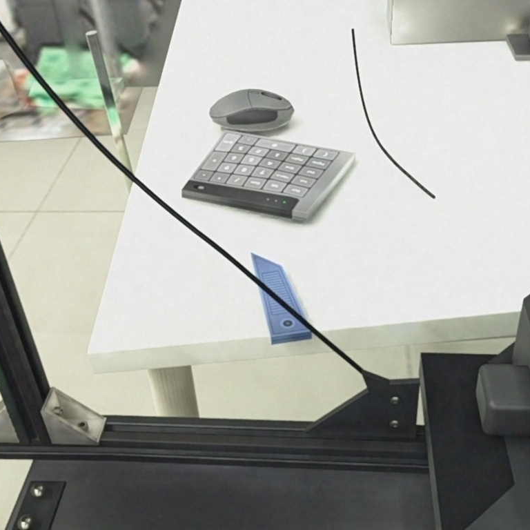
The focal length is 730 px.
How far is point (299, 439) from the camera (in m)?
0.415
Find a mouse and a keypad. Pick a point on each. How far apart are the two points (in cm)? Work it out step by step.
Mouse: pixel (252, 114), depth ≈ 77.9 cm
Keypad: pixel (303, 179), depth ≈ 69.0 cm
Difference in the image plane ≈ 9.1 cm
Depth difference = 77.9 - 69.0 = 8.9 cm
Distance = √(difference in the image plane² + depth difference²) = √(9.1² + 8.9²) = 12.7 cm
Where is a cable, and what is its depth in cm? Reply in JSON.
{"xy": [418, 184], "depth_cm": 67.9}
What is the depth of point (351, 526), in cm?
39.2
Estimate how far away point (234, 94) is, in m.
0.795
